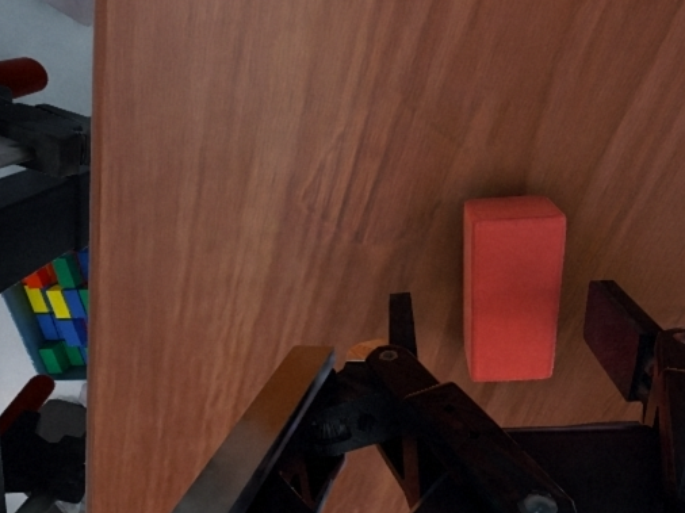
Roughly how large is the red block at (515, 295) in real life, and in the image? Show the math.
Physical size: about 6.4 cm
Opposite edges: (515, 196), (515, 380)
Apparent size = 380 - 196 = 184 px
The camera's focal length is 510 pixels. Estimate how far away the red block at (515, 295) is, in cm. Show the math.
Depth = focal length * physical size / apparent size = 510 * 6.4 / 184 = 17.7 cm
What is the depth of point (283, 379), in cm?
11.0
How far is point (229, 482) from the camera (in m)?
0.08
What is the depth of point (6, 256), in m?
0.41
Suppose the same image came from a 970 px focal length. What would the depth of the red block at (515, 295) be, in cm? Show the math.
Depth = focal length * physical size / apparent size = 970 * 6.4 / 184 = 33.7 cm
